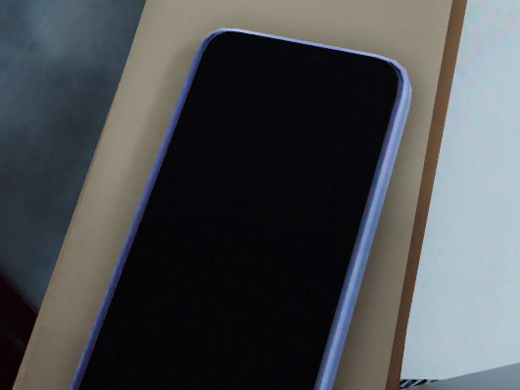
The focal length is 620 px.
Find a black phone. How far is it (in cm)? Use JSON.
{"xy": [290, 247], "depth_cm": 18.7}
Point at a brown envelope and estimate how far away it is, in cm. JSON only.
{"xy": [18, 387], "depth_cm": 21.5}
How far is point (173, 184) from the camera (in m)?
0.206
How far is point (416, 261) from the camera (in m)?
0.194
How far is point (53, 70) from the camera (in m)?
0.495
